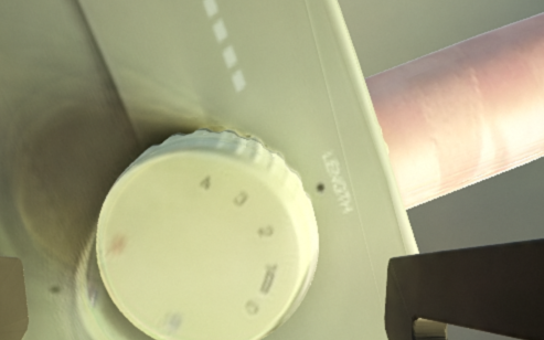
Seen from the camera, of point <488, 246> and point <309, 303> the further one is point <309, 303>.
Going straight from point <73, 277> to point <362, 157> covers 9 cm.
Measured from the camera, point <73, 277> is 12 cm away.
